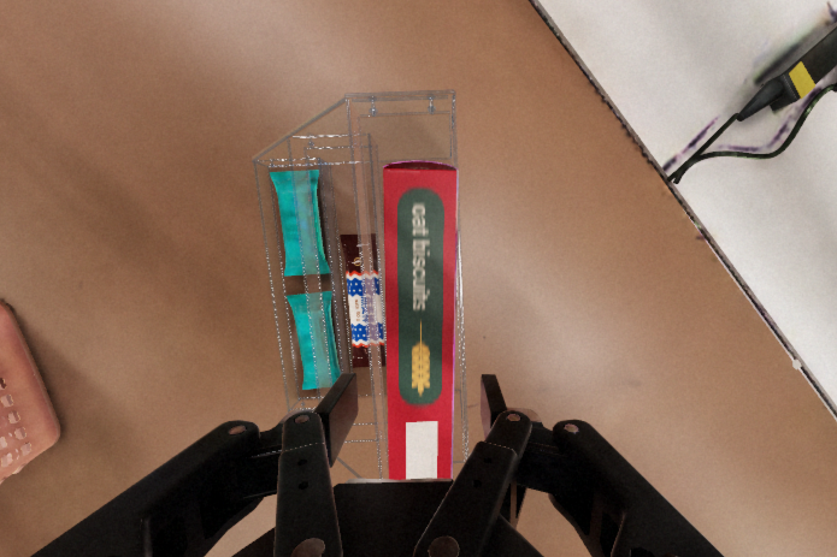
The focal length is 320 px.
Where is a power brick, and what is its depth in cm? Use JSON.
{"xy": [795, 72], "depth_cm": 36.1}
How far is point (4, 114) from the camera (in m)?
0.373
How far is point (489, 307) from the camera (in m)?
0.424
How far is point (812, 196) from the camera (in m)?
0.414
